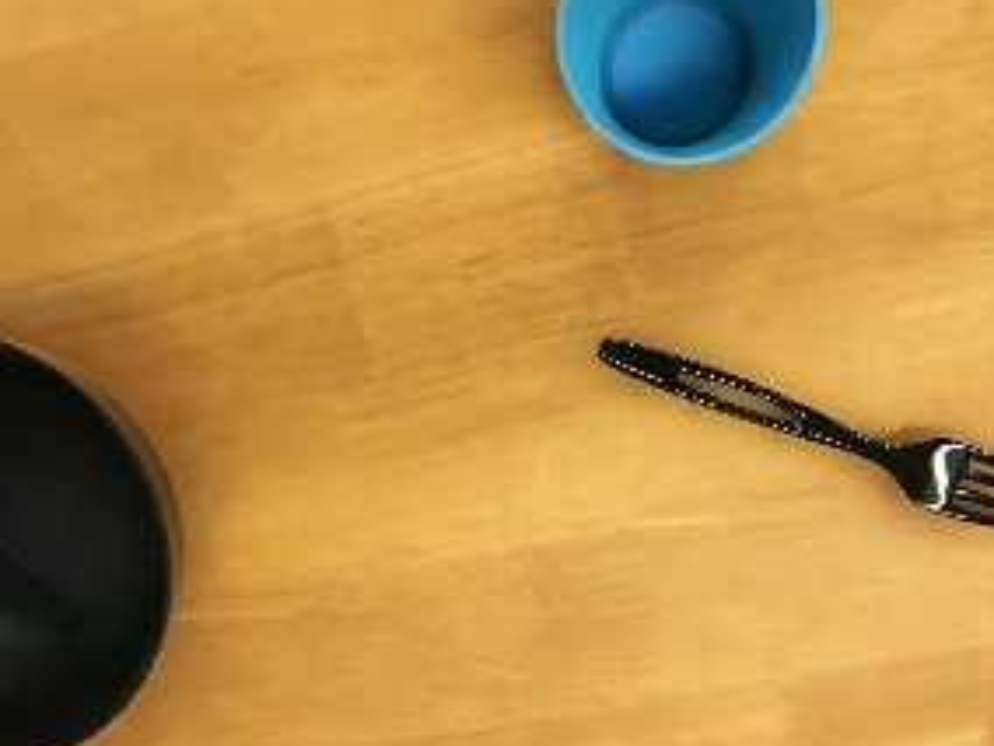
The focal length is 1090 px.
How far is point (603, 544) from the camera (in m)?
0.44
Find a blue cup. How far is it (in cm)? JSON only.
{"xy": [705, 19], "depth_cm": 39.3}
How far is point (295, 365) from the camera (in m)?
0.45
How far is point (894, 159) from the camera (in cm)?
39.9
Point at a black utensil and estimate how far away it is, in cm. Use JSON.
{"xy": [943, 460], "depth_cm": 40.6}
